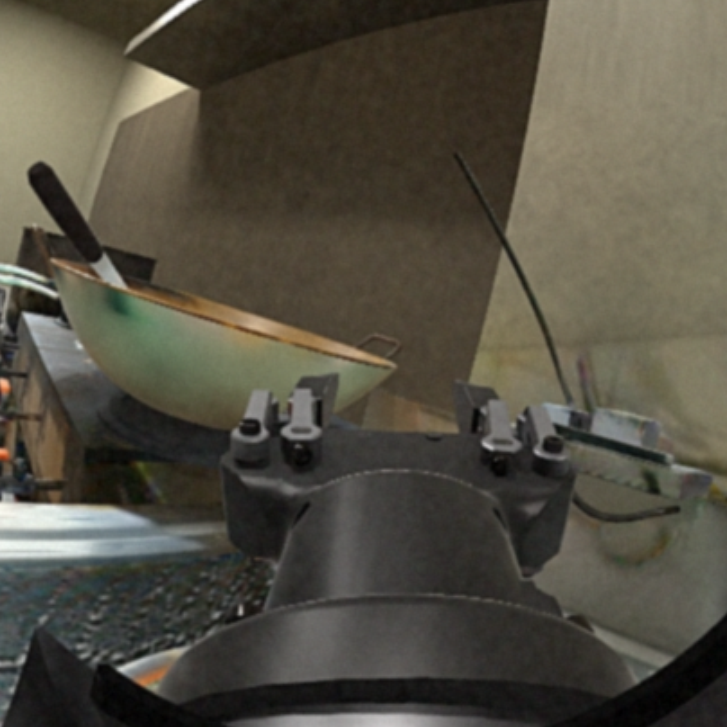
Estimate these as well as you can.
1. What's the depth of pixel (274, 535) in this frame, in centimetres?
11.0 cm
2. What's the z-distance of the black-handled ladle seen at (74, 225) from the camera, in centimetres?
36.7 cm
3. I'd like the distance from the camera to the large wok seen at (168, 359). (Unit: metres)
0.466 m
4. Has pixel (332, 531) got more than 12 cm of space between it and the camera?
No
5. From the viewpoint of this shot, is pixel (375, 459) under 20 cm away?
Yes
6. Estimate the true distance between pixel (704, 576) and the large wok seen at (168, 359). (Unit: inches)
22.0 in
